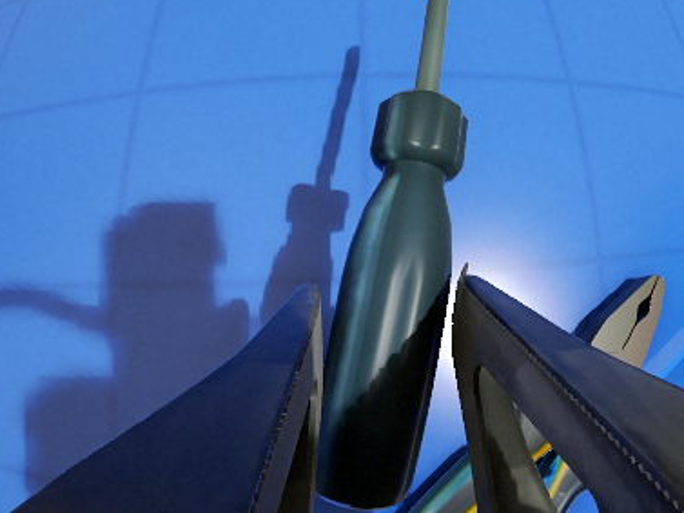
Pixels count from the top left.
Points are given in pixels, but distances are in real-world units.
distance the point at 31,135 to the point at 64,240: 6.2cm
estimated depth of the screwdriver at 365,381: 7.8cm
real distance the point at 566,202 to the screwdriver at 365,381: 14.2cm
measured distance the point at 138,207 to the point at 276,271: 6.5cm
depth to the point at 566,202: 17.3cm
